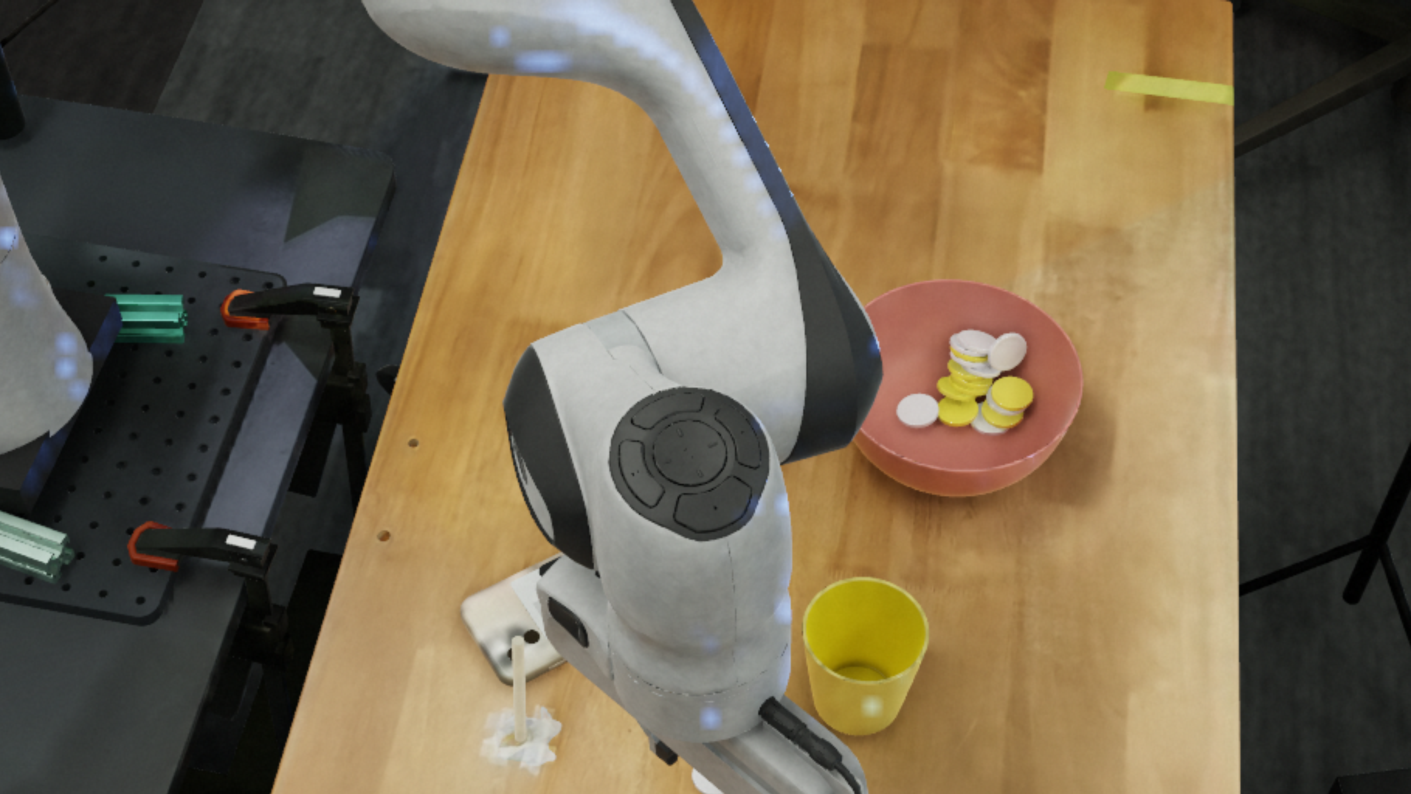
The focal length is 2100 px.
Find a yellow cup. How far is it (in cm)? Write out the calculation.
Position in the image: (850, 628)
Endpoints: (865, 576), (865, 734)
Size in pixels = 734 - 576 = 158 px
Real size ~ 10.1 cm
Distance from the camera = focal length * real size / size in pixels = 2100 * 10.1 / 158 = 134.2 cm
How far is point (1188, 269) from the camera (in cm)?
157.0
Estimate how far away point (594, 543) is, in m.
0.953
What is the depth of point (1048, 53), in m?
1.715
